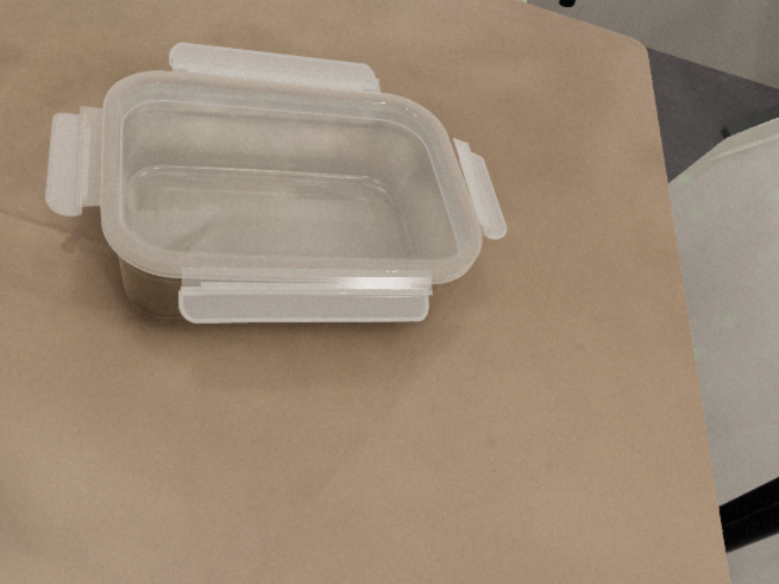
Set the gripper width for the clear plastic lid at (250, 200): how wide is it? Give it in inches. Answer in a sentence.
I'd put it at 9.2 inches.
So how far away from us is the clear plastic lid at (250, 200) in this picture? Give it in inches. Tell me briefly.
Roughly 13.4 inches.
